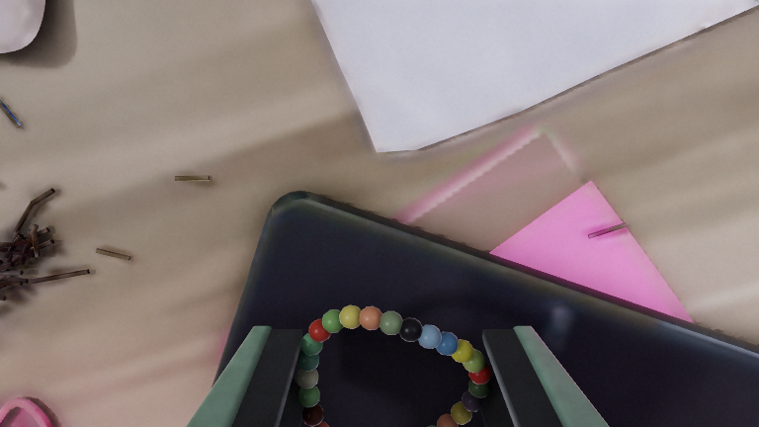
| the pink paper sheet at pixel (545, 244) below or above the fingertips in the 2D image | above |
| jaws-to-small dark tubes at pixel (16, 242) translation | 4.3 inches to the left, then 0.9 inches up, then 1.1 inches forward |
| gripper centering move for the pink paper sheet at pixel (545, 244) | 1.8 inches to the right, then 0.9 inches up |
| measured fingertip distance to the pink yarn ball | 5.0 inches |
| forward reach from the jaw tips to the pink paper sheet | 1.2 inches |
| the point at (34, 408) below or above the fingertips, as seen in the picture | below |
